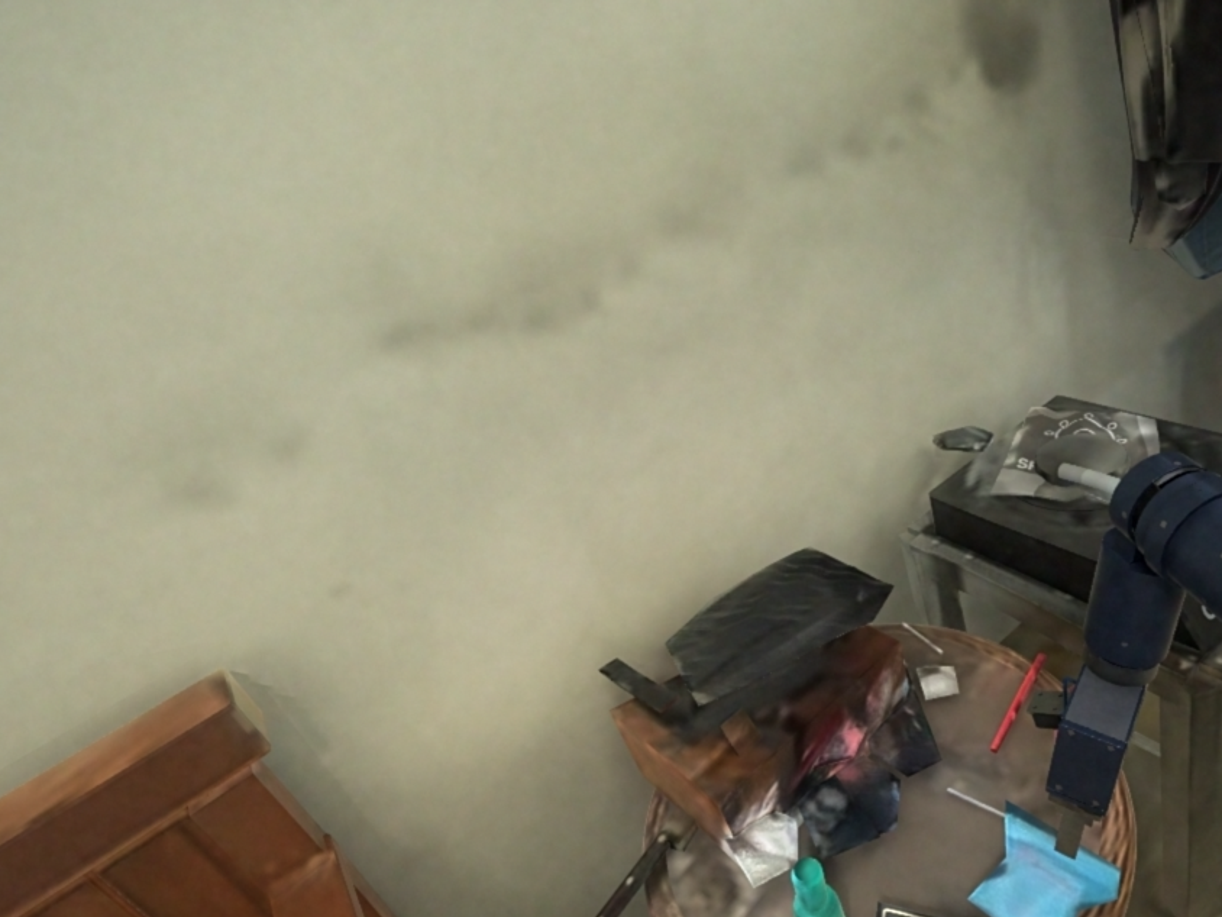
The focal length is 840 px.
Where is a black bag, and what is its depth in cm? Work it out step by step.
Pixel: (720, 655)
Edge pixels: (677, 666), (862, 572)
Size in pixels = sqrt((862 - 677)^2 + (666 - 572)^2) = 208 px
Real size ≈ 23.1 cm
Distance from the camera = focal length * real size / size in pixels = 840 * 23.1 / 208 = 93.3 cm
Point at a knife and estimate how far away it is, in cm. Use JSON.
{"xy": [684, 830], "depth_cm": 92.9}
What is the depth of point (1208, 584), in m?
0.474
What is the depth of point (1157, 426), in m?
1.147
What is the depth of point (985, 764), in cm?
91.6
